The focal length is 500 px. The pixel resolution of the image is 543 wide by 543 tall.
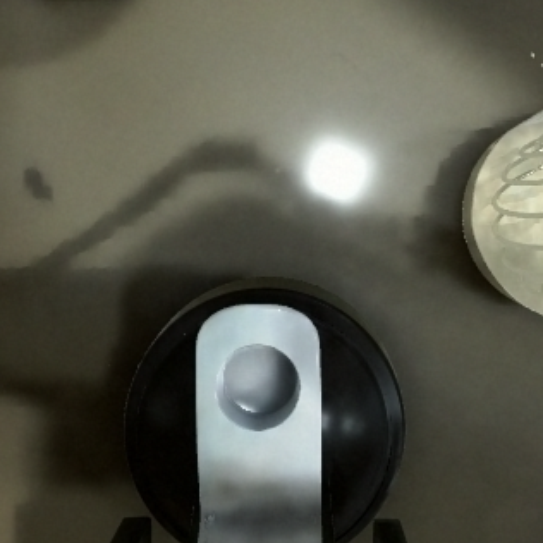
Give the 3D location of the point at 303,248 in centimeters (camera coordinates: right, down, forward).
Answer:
(1.2, -0.9, 18.4)

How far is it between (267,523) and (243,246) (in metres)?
0.09

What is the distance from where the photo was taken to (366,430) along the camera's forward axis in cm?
16.1

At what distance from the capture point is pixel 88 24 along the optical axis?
0.591ft

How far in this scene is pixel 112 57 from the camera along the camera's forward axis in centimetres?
18.1

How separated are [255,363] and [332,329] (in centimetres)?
3.0

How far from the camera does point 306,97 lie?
17.9cm

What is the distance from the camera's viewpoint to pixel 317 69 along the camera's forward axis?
0.18 meters

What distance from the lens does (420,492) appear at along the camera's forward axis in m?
0.19

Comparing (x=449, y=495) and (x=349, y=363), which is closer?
(x=349, y=363)

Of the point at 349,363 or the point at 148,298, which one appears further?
the point at 148,298

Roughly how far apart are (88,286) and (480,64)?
0.17 meters

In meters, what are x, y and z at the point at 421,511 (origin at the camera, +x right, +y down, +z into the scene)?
(0.056, 0.087, 0.192)

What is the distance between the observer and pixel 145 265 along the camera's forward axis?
0.19 metres

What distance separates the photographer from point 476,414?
18.7 centimetres

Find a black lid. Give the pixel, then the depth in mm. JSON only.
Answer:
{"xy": [310, 451], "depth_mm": 141}

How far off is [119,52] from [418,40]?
0.11m
